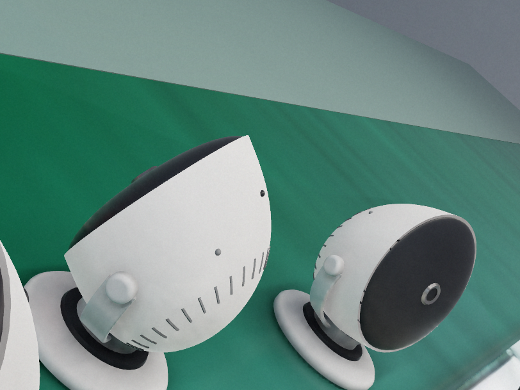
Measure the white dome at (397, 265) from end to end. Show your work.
Real size ≈ 14.7 cm
Edge pixels: (304, 359), (450, 213)
Size in the image = √((450 - 304)² + (359 - 213)²) = 206 px
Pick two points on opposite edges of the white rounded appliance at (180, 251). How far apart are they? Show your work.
Real size ≈ 14.6 cm
Edge pixels: (57, 379), (261, 168)
Size in the image = √((261 - 57)² + (379 - 168)²) = 293 px
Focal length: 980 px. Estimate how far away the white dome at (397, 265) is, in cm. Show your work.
Depth = focal length · real size / size in the image = 980 · 14.7 / 206 = 69.9 cm
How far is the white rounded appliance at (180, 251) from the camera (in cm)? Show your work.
Depth = focal length · real size / size in the image = 980 · 14.6 / 293 = 48.8 cm
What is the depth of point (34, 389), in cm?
27.5
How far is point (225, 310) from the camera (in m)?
0.487
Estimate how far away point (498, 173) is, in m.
1.997
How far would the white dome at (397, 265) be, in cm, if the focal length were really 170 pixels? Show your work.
Depth = focal length · real size / size in the image = 170 · 14.7 / 206 = 12.1 cm
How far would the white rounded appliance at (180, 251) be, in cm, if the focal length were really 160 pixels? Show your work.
Depth = focal length · real size / size in the image = 160 · 14.6 / 293 = 8.0 cm
